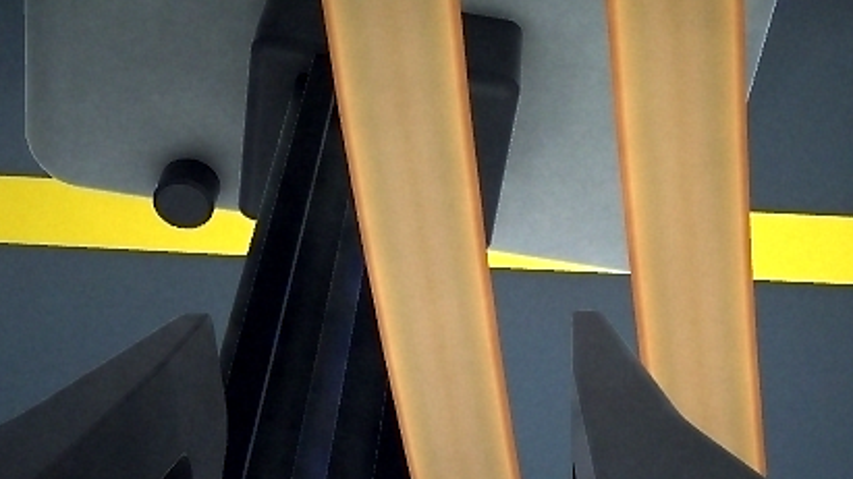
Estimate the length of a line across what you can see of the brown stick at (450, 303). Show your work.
Real size ≈ 1.8 cm
Endpoints: (376, 314), (493, 297)
Apparent size = √((493 − 376)² + (314 − 297)²) = 118 px
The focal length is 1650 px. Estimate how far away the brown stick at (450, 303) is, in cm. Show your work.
Depth = focal length × real size ÷ apparent size = 1650 × 1.8 ÷ 118 = 25.2 cm
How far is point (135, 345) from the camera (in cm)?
14.2
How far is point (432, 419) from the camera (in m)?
0.26
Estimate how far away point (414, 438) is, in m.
0.27
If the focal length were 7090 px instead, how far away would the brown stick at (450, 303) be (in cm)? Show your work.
Depth = focal length × real size ÷ apparent size = 7090 × 1.8 ÷ 118 = 108.2 cm
